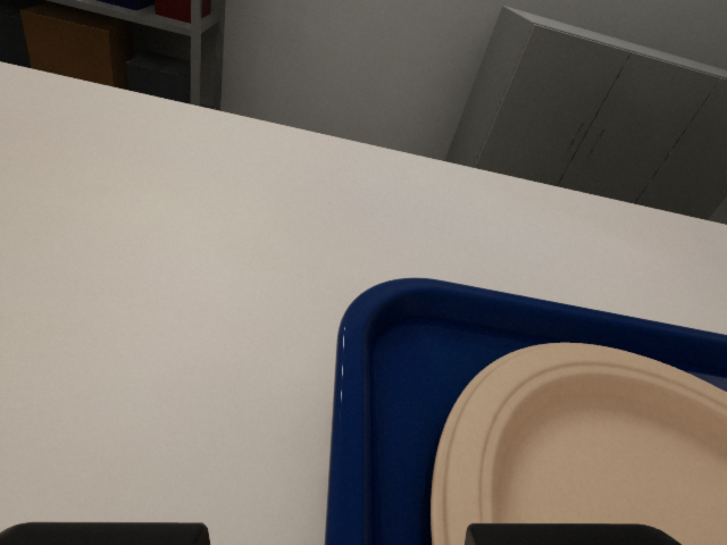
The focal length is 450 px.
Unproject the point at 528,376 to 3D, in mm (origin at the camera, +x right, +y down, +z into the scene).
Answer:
(77, 49, 210)

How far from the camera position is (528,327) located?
270mm

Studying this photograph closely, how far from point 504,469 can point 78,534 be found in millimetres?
177

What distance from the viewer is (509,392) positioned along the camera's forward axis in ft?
0.654

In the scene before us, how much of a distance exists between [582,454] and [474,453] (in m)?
0.069

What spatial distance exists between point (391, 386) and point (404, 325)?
4.7cm

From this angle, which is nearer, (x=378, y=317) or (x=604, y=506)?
(x=604, y=506)

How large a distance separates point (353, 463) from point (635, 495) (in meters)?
0.128

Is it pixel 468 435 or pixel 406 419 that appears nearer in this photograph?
pixel 468 435

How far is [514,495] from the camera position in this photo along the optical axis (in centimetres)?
18.1

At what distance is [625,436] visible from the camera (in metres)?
0.220

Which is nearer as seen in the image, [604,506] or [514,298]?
[604,506]

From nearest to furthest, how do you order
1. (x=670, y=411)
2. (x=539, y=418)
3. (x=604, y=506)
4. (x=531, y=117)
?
(x=604, y=506) → (x=539, y=418) → (x=670, y=411) → (x=531, y=117)

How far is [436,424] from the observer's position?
0.676 feet

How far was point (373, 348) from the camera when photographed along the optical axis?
0.769 feet

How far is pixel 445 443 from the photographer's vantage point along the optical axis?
174mm

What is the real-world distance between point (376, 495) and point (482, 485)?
4.1 centimetres

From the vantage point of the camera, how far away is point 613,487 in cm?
19.6

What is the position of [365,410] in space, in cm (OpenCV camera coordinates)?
(0.1, 5.8, 18.8)

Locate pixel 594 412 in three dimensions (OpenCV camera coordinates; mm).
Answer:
(116, 71, 227)

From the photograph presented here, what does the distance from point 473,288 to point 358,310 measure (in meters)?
0.080

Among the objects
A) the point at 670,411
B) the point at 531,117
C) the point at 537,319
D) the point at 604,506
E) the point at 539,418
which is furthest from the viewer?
the point at 531,117

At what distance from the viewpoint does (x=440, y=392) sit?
0.221 metres
